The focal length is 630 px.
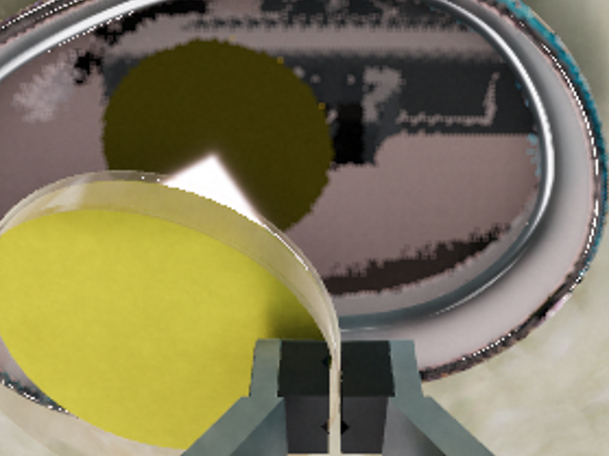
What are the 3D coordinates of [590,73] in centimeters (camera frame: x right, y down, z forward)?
(7.3, -3.9, 14.6)

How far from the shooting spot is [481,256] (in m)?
0.175

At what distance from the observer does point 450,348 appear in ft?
0.575

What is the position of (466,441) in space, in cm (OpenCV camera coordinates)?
(2.6, 3.6, 9.9)

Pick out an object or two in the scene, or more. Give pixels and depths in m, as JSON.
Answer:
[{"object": "clear culture dish", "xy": [36, 424], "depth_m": 0.143}]

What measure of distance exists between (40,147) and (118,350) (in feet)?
0.202

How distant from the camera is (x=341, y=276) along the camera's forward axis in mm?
180

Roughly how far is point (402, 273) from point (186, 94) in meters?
0.078

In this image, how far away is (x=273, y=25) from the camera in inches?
5.55

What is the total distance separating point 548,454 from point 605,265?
0.097 meters

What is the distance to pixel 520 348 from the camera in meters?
0.199

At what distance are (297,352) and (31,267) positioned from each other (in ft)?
0.193

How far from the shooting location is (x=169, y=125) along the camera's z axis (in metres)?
0.156

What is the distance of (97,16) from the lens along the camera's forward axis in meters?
0.140

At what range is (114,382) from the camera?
0.144m
